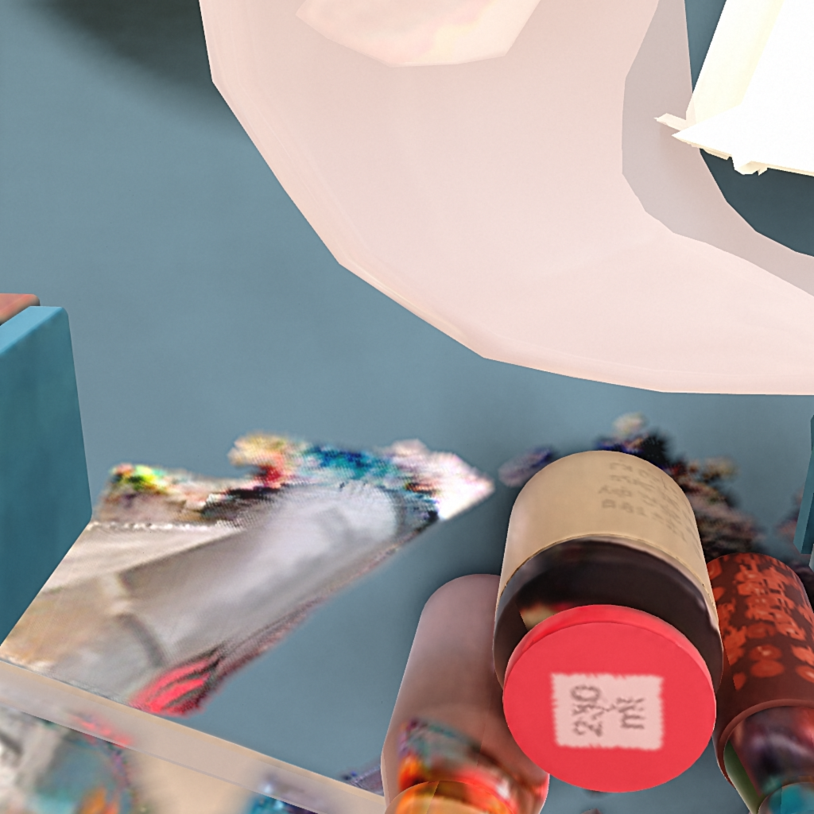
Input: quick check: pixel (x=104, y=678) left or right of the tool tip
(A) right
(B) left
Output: B
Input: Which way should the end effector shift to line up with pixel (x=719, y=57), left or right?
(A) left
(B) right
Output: B
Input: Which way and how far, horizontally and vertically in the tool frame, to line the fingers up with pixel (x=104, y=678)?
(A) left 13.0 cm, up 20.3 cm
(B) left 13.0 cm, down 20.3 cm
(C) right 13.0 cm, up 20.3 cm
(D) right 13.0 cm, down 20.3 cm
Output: B
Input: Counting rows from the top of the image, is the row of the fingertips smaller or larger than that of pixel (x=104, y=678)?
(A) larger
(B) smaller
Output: B
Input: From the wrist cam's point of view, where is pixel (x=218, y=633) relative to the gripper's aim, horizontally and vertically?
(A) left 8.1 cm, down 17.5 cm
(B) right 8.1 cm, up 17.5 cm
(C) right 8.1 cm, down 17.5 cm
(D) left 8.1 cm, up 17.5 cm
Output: A
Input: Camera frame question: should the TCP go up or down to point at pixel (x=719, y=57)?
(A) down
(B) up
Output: B
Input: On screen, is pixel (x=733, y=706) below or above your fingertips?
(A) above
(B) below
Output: B
